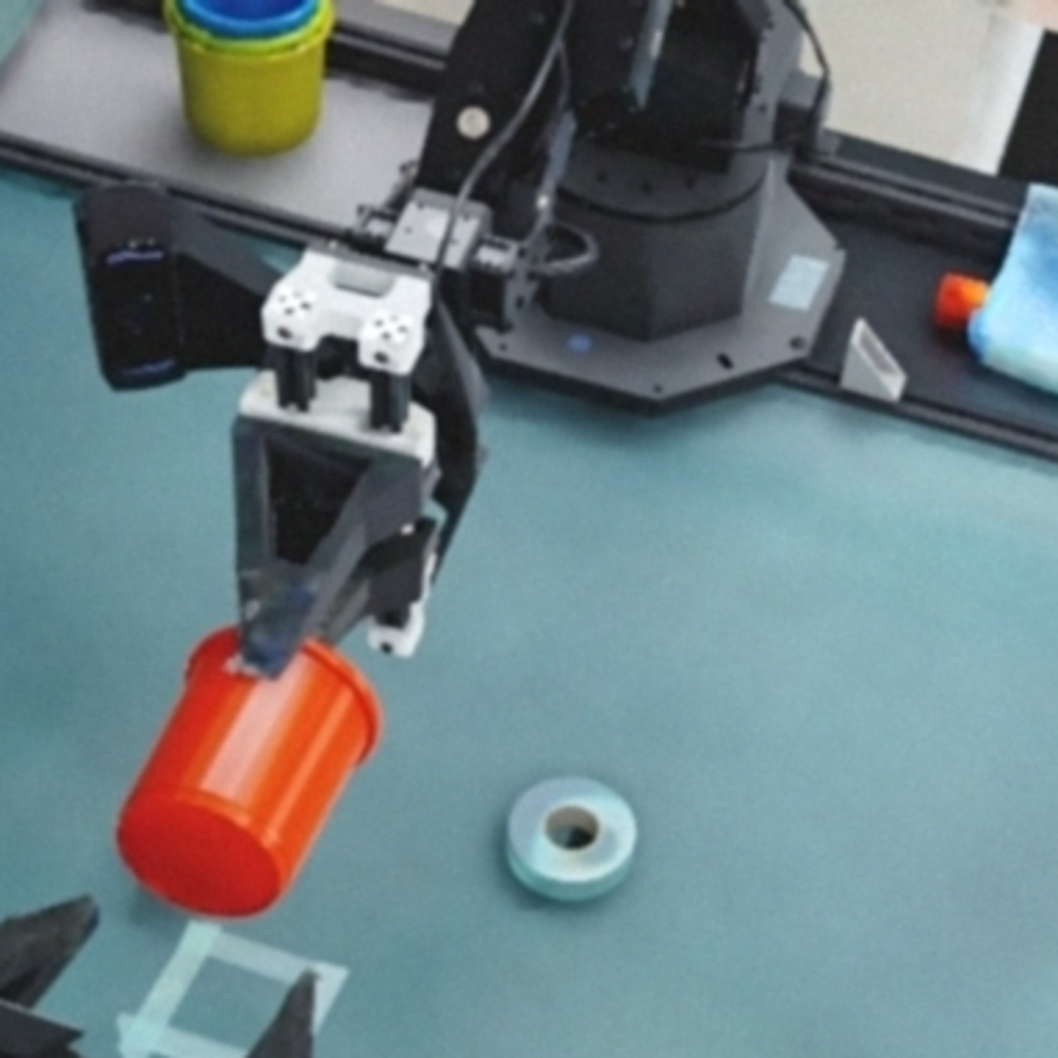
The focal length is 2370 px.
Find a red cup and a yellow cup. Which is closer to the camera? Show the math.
Red cup: pixel (256, 799), depth ≈ 68.0 cm
Yellow cup: pixel (242, 106), depth ≈ 122.2 cm
Comparison: 68.0 < 122.2
Closer: red cup
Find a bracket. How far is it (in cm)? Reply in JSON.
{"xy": [865, 372], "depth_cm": 115.9}
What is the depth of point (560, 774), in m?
1.014
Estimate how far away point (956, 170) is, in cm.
133.3
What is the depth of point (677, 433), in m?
1.159
